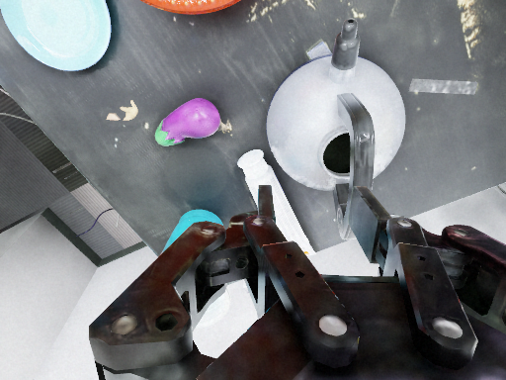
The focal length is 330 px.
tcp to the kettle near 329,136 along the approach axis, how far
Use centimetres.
11.8
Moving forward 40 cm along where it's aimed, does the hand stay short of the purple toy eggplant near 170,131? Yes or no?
No
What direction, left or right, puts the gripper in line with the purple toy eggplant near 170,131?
left
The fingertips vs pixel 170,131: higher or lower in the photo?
Lower
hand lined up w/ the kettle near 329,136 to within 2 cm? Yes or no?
No
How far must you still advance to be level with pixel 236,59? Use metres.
0.203
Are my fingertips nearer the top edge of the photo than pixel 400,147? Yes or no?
No
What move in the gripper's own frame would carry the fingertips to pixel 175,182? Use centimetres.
12.6 left, 8.1 down, 22.6 forward
